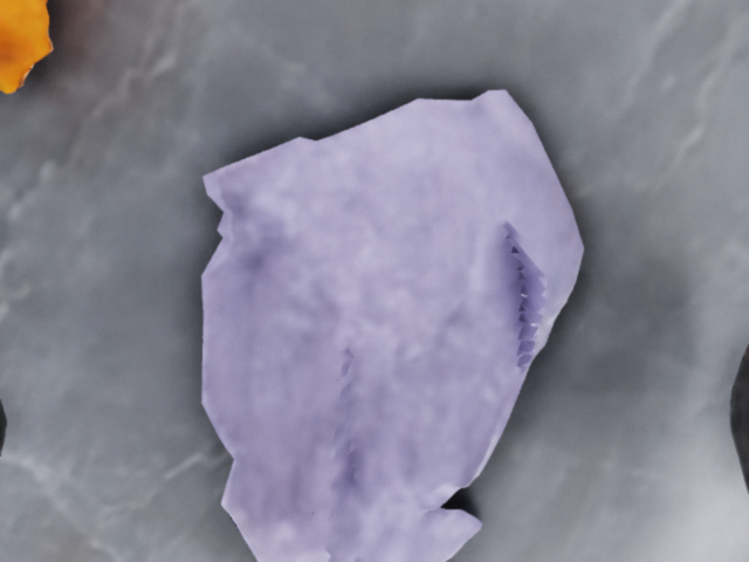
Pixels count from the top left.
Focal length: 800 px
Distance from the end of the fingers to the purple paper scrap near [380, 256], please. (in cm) 1.7
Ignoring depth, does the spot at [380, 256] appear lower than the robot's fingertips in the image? no
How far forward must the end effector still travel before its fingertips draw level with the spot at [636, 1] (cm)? 3.7
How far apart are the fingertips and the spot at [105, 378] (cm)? 4.1
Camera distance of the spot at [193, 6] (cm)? 11.0
